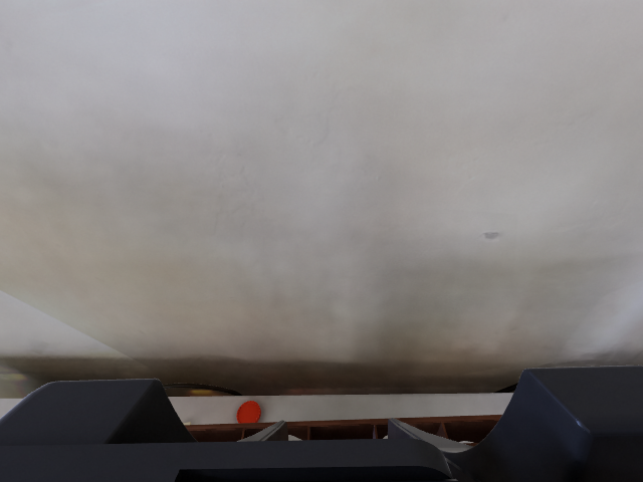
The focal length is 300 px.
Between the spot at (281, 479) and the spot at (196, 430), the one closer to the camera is the spot at (281, 479).
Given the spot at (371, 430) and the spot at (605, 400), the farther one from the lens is the spot at (371, 430).
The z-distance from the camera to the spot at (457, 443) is 8.7 centimetres.
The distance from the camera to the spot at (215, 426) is 15.5 centimetres.
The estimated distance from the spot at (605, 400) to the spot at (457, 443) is 6.2 centimetres.
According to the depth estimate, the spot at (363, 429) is 15.6 centimetres from the camera.
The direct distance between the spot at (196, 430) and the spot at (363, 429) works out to 8.8 centimetres.
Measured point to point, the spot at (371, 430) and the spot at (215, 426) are 8.2 centimetres apart.
